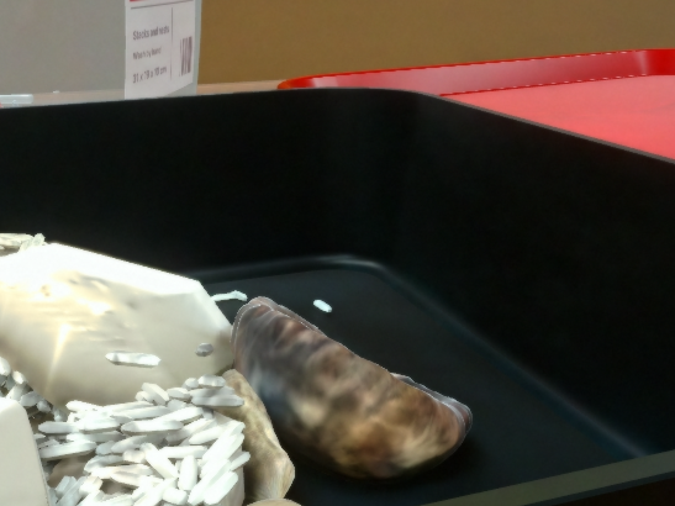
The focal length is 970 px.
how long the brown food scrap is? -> ~0.035 m
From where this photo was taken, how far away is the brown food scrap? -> ~0.130 m
